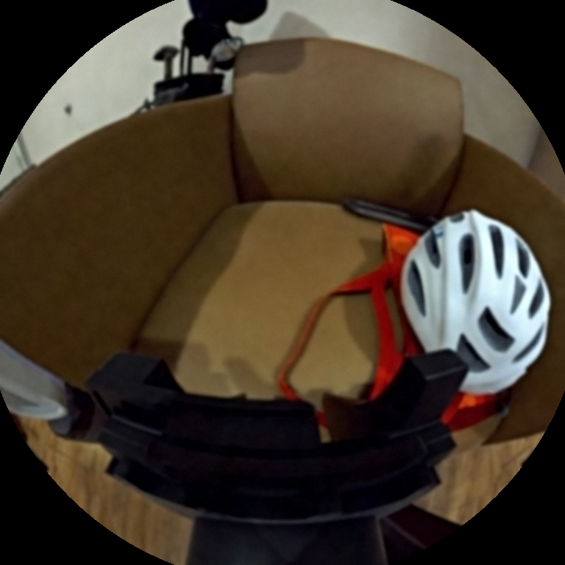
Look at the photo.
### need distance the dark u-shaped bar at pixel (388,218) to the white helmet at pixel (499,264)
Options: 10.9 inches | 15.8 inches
10.9 inches

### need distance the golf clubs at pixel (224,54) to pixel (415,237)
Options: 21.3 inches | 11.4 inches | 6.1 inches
21.3 inches

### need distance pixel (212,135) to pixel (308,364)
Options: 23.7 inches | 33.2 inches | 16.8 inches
16.8 inches

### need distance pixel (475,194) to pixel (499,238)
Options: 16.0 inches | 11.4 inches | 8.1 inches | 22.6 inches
11.4 inches

